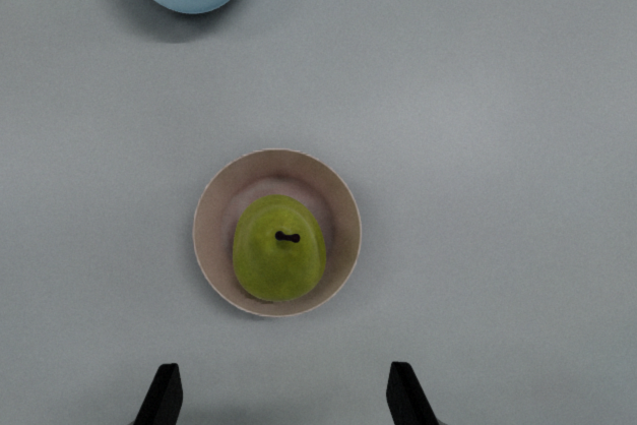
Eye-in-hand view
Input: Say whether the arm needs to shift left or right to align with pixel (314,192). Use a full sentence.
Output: Relative to the gripper, pixel (314,192) is on the right.
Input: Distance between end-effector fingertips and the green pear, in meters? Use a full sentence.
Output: The distance from the fingertips to the green pear is 0.058 meters.
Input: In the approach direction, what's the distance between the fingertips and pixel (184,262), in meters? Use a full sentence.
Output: Pixel (184,262) lies ahead of the gripper tips, along the gripper axis, by 0.128 meters.
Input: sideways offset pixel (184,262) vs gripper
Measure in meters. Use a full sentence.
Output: The left-right offset of pixel (184,262) with respect to the end effector is 0.084 meters to the left.
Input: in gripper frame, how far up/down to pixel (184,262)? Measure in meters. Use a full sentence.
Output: In the gripper's frame, the vertical correction needed to align with pixel (184,262) is 0.024 meters down.
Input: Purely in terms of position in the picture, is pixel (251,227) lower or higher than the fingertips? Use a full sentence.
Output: In the picture, pixel (251,227) appears higher than the fingertips.
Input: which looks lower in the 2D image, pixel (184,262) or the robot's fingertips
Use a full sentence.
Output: In the 2D image, the robot's fingertips appear lower than pixel (184,262).
